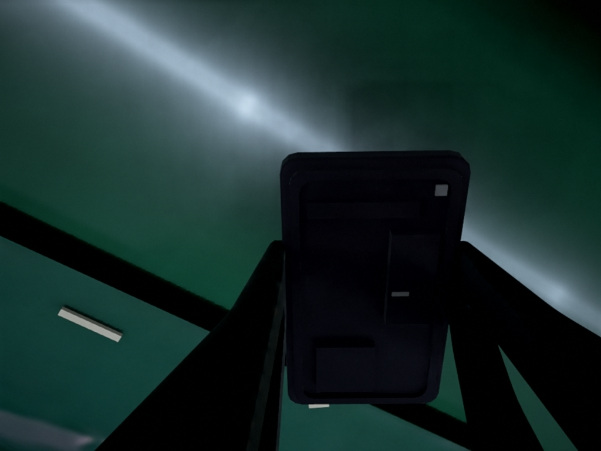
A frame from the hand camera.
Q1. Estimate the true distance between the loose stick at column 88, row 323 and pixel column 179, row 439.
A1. 12.0cm

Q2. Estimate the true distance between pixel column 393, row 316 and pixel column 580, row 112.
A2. 8.6cm

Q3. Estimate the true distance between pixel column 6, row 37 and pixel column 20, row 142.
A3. 2.9cm

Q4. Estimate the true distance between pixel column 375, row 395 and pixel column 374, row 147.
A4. 7.0cm

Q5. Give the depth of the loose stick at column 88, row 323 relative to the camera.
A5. 16.3cm

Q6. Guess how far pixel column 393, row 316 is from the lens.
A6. 11.7cm

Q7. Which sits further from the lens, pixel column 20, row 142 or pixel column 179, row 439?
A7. pixel column 20, row 142

